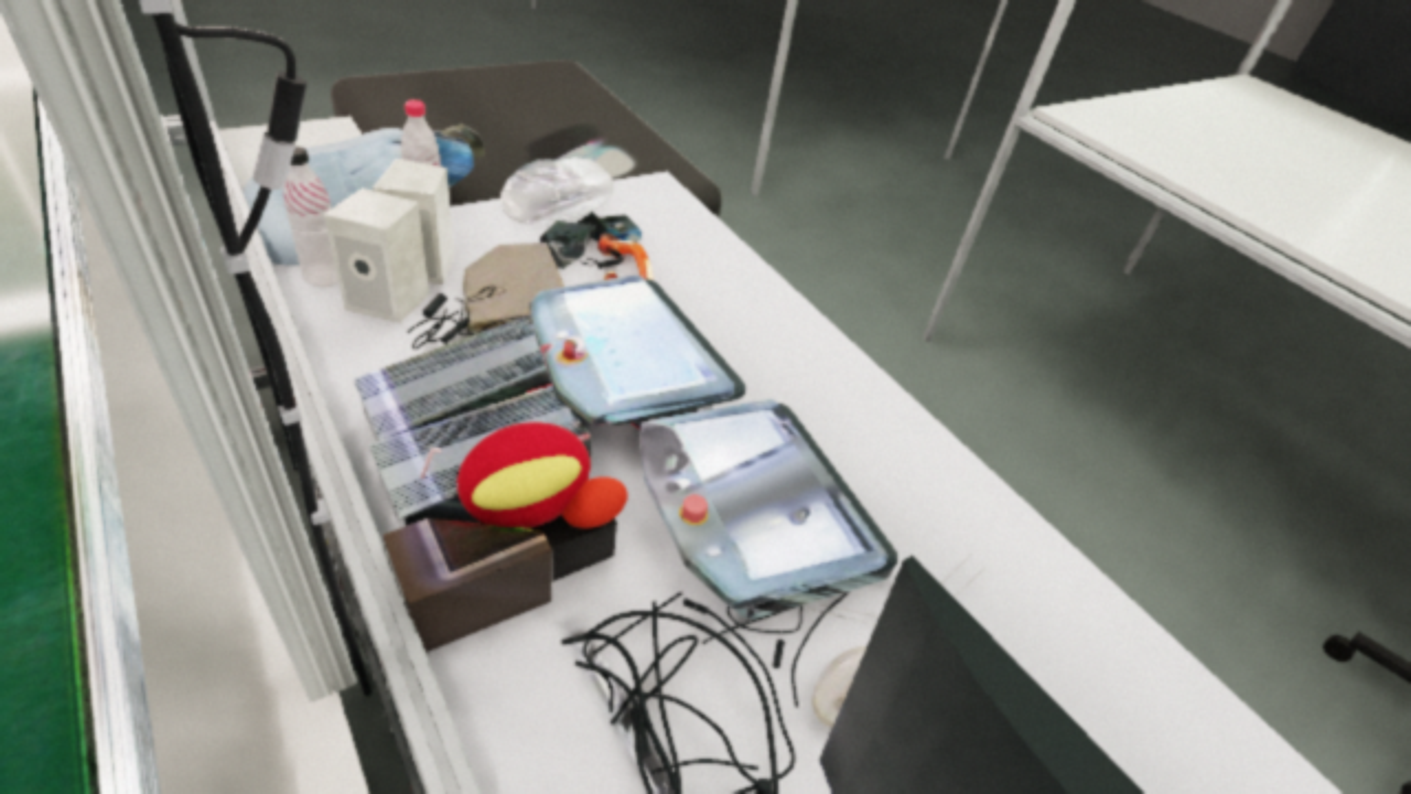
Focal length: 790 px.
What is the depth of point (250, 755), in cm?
65.8
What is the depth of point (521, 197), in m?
1.545
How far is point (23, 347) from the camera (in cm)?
68.8
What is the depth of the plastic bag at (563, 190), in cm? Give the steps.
Actual size ≈ 22.7 cm
Opposite edges: (500, 194), (612, 187)
Size in the image = √((612 − 500)² + (194 − 187)²) = 112 px
Depth = focal length × actual size ÷ size in the image = 790 × 22.7 ÷ 112 = 160.1 cm
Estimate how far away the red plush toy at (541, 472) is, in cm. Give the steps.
Actual size ≈ 11.3 cm
Opposite edges: (540, 421), (543, 524)
Size in the image = √((543 − 540)² + (524 − 421)²) = 103 px
Depth = focal length × actual size ÷ size in the image = 790 × 11.3 ÷ 103 = 86.7 cm
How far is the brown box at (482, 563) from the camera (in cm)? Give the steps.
Actual size ≈ 15.2 cm
Opposite edges: (401, 594), (546, 540)
Size in the image = √((546 − 401)² + (594 − 540)²) = 155 px
Depth = focal length × actual size ÷ size in the image = 790 × 15.2 ÷ 155 = 77.5 cm
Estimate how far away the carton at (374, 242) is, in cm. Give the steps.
Actual size ≈ 19.4 cm
Opposite edges: (368, 190), (385, 319)
Size in the image = √((385 − 368)² + (319 − 190)²) = 130 px
Depth = focal length × actual size ÷ size in the image = 790 × 19.4 ÷ 130 = 117.9 cm
